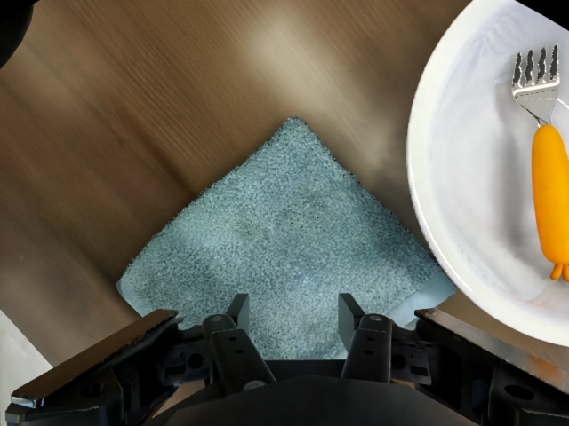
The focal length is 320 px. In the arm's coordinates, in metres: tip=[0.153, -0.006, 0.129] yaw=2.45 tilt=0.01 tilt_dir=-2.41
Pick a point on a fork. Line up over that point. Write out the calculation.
Fork: at (546, 202)
Going straight down, the gripper lands at: (290, 288)
Error right in the image ~ 0.160 m
Error up in the image ~ 0.060 m
Image right, in the arm's axes = (cos(yaw), sin(yaw)) = (cos(2.45), sin(2.45)) = (-0.770, 0.638)
Image up, in the arm's axes = (-sin(yaw), cos(yaw)) = (-0.638, -0.770)
Move = error right * image right + error up * image up = 0.160 * (-0.770, 0.638) + 0.060 * (-0.638, -0.770) = (-0.161, 0.056) m
Target = tip + move = (0.153, -0.006) + (-0.161, 0.056) = (-0.008, 0.050) m
Distance to move = sqrt((-0.161)**2 + 0.056**2) = 0.170 m
Lined up before the move (within 0.02 m)? 0.170 >= 0.02, so no
